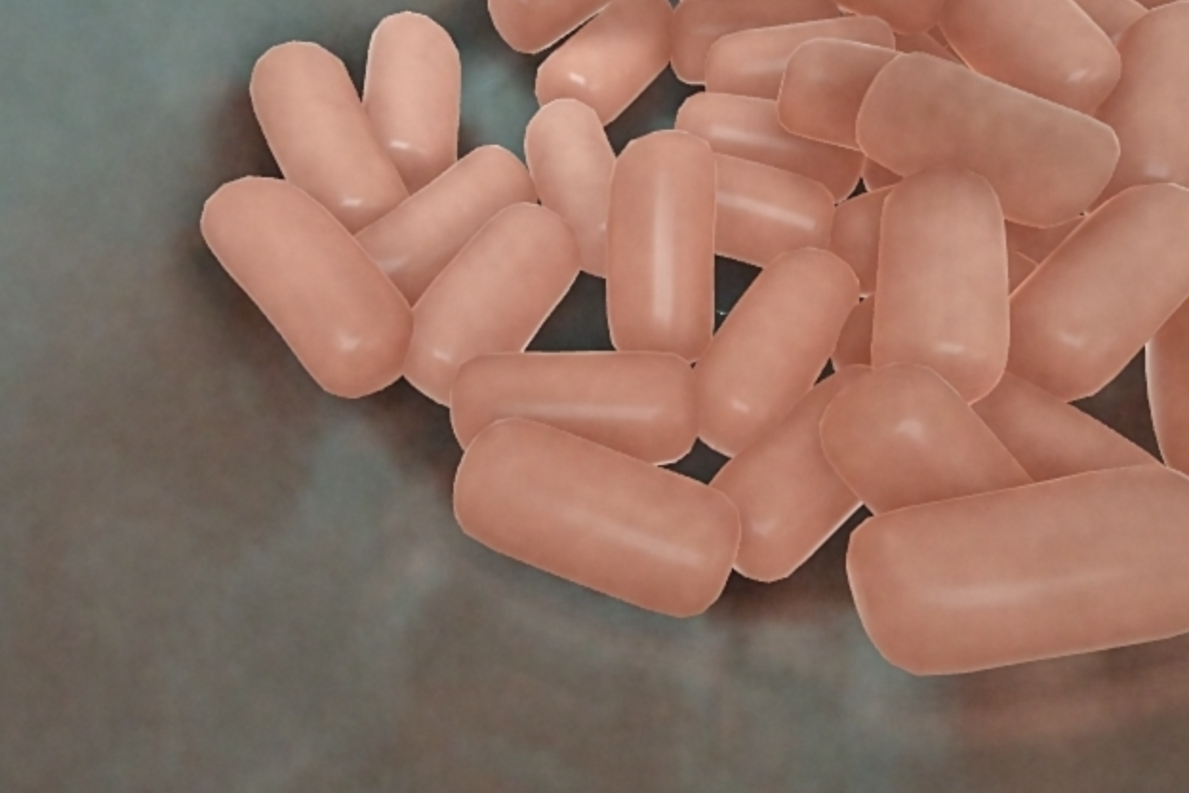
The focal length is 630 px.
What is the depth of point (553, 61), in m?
0.133
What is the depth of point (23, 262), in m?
0.073
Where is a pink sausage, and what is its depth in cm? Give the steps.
Position in the image: (349, 328)
Opposite edges: (232, 181), (394, 381)
Size in pixels = sqrt((394 - 232)**2 + (381 - 181)**2) = 257 px
True size ~ 3.9 cm
Distance = focal length * true size / size in pixels = 630 * 3.9 / 257 = 9.6 cm
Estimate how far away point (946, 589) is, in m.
0.066
